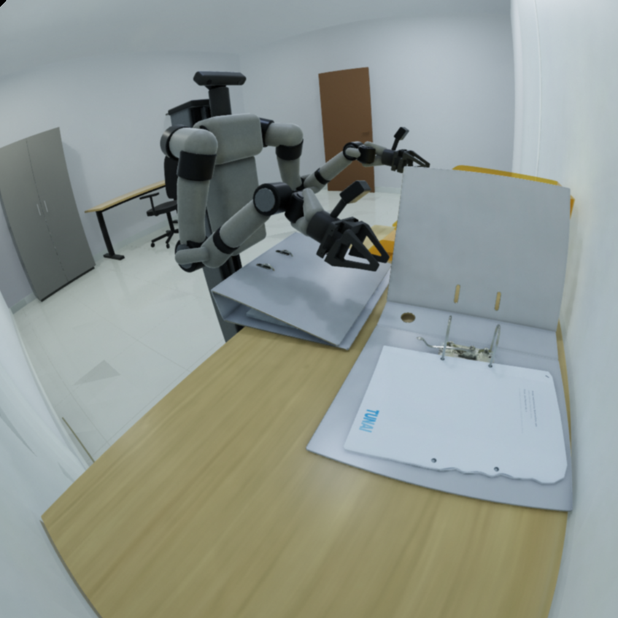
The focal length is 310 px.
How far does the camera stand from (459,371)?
435mm

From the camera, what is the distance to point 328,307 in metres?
0.601

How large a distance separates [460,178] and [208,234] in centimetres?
76.4

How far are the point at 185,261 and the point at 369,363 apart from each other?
489 millimetres

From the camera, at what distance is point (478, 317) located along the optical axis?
525 mm

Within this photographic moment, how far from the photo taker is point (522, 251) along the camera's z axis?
0.477 meters

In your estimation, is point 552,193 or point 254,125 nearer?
point 552,193

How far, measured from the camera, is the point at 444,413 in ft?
1.239

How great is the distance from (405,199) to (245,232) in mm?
332

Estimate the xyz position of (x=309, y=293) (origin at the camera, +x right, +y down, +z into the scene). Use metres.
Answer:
(0.001, -0.032, 0.631)

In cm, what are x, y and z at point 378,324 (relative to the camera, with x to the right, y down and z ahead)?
(12.9, 2.9, 56.7)

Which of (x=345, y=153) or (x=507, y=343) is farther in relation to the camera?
(x=345, y=153)

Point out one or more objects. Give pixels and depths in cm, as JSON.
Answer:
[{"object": "grey lever arch binder", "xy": [474, 434], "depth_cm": 33.9}]

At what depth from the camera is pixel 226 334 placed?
122.2cm

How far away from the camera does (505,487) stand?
26.8 cm

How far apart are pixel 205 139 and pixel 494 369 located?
0.717 meters

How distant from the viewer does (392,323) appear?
0.562 m

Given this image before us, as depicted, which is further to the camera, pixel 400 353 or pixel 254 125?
pixel 254 125
